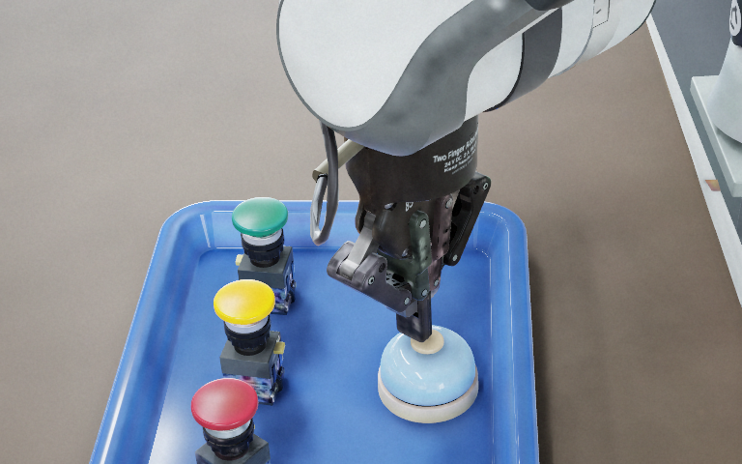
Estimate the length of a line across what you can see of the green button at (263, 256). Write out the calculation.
True size ≈ 3.9 cm
Edge pixels: (235, 259), (292, 254)
Size in pixels = sqrt((292 - 235)^2 + (259 - 254)^2) = 57 px
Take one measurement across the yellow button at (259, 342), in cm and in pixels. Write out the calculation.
True size ≈ 3.6 cm
Edge pixels: (224, 346), (281, 340)
Size in pixels = sqrt((281 - 224)^2 + (346 - 340)^2) = 57 px
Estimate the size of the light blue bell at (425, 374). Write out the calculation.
True size ≈ 6.3 cm
Edge pixels: (378, 374), (478, 374)
Size in pixels = 478 - 378 = 100 px
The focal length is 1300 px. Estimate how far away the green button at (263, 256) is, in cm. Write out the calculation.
Depth = focal length * true size / size in pixels = 1300 * 3.9 / 57 = 88.9 cm
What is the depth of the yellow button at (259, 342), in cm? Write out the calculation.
Depth = focal length * true size / size in pixels = 1300 * 3.6 / 57 = 82.1 cm
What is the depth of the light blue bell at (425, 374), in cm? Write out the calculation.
Depth = focal length * true size / size in pixels = 1300 * 6.3 / 100 = 81.9 cm
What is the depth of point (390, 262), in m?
0.769
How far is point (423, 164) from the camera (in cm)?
69.2
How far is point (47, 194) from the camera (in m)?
1.029
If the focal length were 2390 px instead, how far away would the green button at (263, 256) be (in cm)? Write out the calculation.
Depth = focal length * true size / size in pixels = 2390 * 3.9 / 57 = 163.5 cm
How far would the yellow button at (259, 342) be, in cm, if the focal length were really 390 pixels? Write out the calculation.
Depth = focal length * true size / size in pixels = 390 * 3.6 / 57 = 24.6 cm
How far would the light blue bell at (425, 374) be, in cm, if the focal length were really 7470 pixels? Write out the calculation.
Depth = focal length * true size / size in pixels = 7470 * 6.3 / 100 = 470.6 cm
